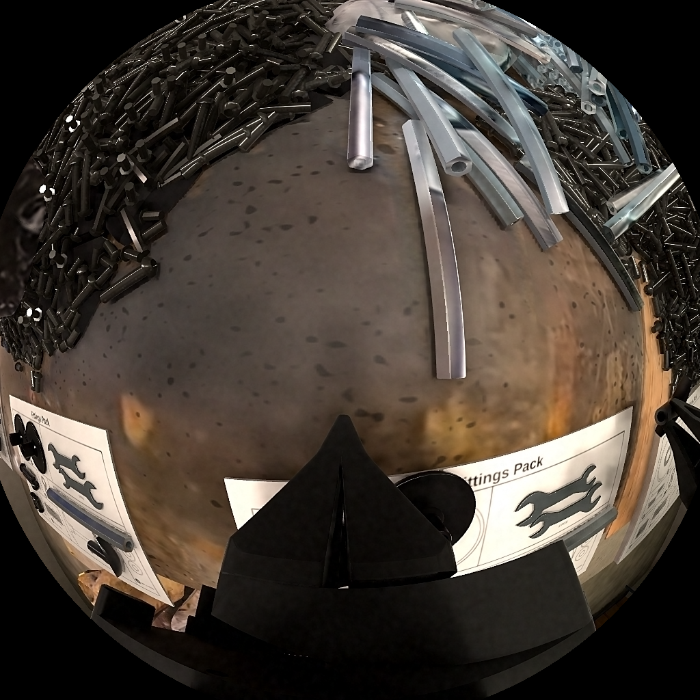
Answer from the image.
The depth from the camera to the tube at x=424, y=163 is 13 cm.
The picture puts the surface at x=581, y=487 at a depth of 14 cm.
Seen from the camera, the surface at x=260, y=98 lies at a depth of 12 cm.
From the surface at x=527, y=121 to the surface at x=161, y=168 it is 28 cm.
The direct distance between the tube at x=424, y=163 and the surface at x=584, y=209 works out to 16 cm.
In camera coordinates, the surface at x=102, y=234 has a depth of 14 cm.
